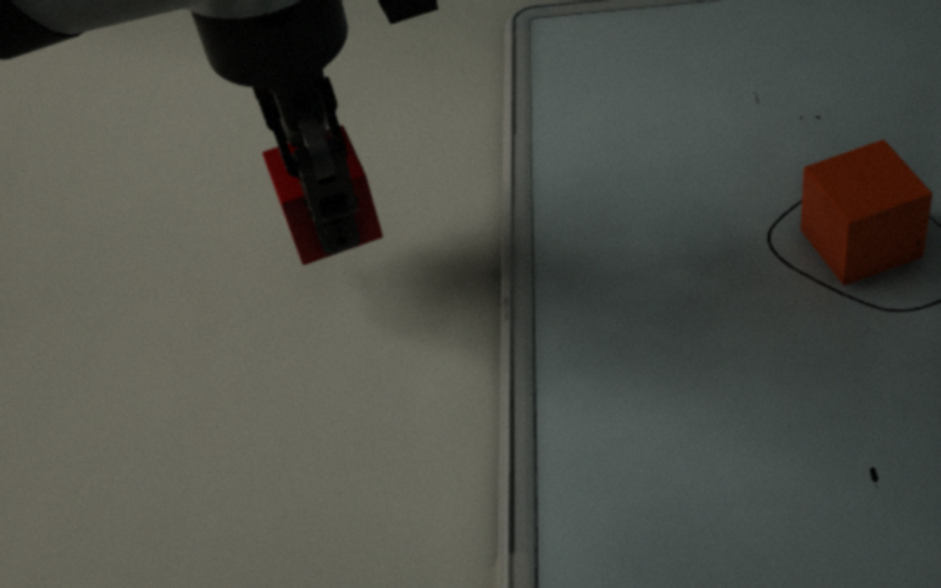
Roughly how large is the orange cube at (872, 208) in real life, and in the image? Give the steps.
Actual size: about 7.7 cm
Opposite edges: (803, 233), (929, 189)
Apparent size = sqrt((929 - 803)^2 + (233 - 189)^2) = 133 px
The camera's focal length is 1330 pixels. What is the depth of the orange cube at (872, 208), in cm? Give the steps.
Distance = focal length * actual size / apparent size = 1330 * 7.7 / 133 = 77.0 cm
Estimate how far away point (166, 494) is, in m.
0.722
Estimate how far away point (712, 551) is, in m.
0.635
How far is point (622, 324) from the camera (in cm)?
74.0
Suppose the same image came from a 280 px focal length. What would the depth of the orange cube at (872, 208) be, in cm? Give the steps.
Distance = focal length * actual size / apparent size = 280 * 7.7 / 133 = 16.2 cm
